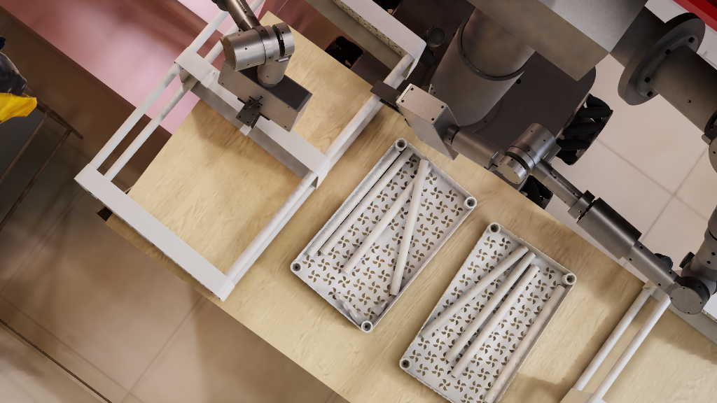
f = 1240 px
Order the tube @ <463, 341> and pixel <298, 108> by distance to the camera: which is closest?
pixel <298, 108>
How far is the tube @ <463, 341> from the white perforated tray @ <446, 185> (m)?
0.30 metres
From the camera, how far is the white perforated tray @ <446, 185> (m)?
2.41 metres
